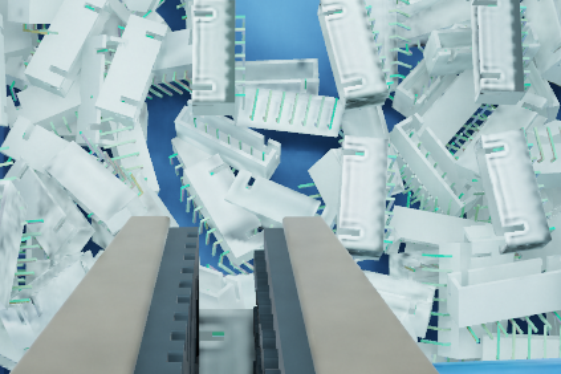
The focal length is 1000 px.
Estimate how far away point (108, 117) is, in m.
0.19
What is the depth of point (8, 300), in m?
0.16
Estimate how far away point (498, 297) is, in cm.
16.5
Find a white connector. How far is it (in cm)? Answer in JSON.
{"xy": [509, 207], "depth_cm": 16.6}
